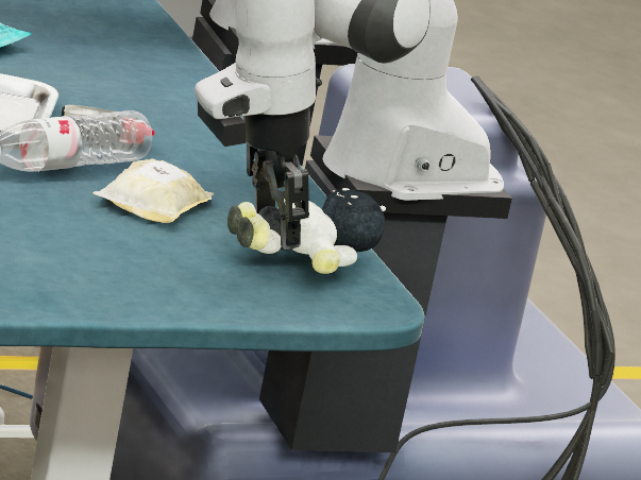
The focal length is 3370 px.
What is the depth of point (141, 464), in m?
4.34
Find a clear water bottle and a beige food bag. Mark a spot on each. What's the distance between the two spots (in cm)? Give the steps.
Clear water bottle: at (32, 144), depth ≈ 393.2 cm
Beige food bag: at (163, 194), depth ≈ 389.7 cm
Offset across the image ≈ 16.5 cm
Depth offset = 393.2 - 389.7 = 3.5 cm
Distance = √(offset across the image² + depth offset²) = √(16.5² + 3.5²) = 16.9 cm
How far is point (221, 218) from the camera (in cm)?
394.7
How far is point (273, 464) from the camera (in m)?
4.22
